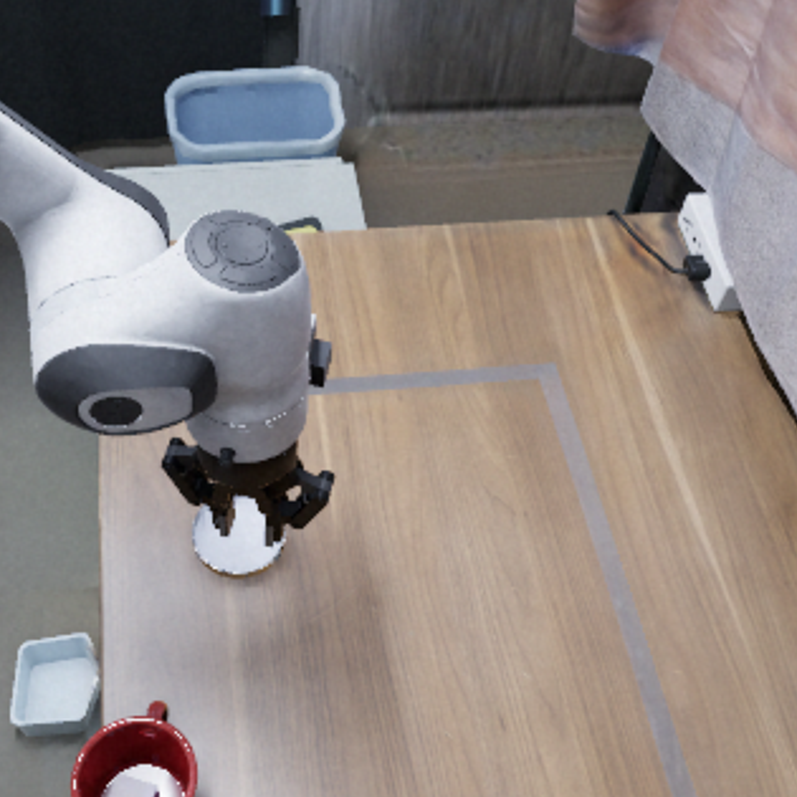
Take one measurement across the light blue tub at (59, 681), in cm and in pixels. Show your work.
True size ≈ 14.2 cm
Edge pixels: (55, 638), (55, 733)
Apparent size = 733 - 638 = 95 px
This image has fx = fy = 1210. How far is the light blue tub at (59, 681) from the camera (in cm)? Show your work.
Depth = focal length * true size / apparent size = 1210 * 14.2 / 95 = 180.9 cm
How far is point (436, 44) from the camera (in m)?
2.64
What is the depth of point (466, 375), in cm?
125.7
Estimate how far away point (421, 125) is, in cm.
281.5
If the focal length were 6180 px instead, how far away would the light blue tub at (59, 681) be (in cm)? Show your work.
Depth = focal length * true size / apparent size = 6180 * 14.2 / 95 = 923.7 cm
